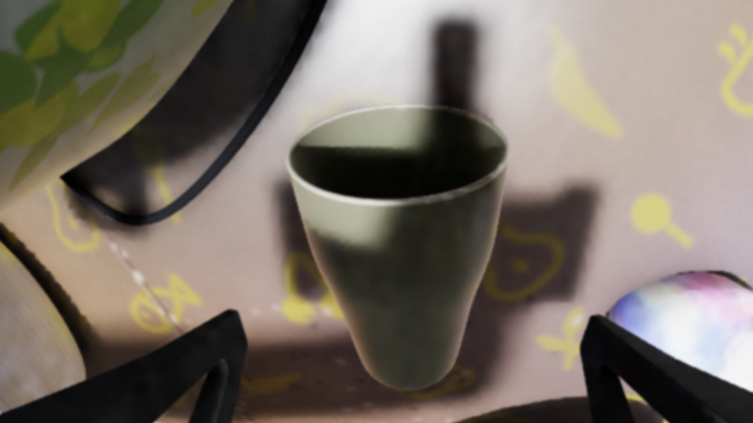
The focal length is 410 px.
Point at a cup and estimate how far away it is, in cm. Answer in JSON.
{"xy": [409, 295], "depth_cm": 12.8}
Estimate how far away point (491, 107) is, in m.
0.172
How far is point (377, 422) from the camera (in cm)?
26.9
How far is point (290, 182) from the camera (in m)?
0.186
